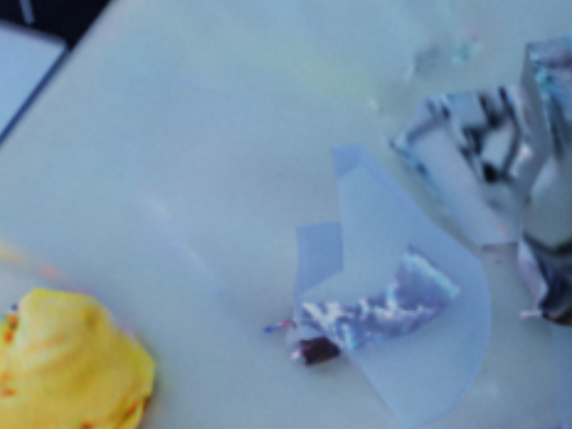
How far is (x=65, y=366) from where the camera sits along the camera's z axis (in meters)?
0.909

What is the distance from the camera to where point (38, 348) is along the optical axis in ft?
3.000

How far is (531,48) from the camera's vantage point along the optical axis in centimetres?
106.1

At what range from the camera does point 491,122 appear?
3.526 ft

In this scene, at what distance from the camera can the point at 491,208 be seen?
1027 millimetres

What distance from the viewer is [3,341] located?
0.914 meters

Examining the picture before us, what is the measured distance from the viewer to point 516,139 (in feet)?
3.464

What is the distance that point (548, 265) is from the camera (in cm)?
94.9

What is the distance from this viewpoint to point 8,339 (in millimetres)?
917
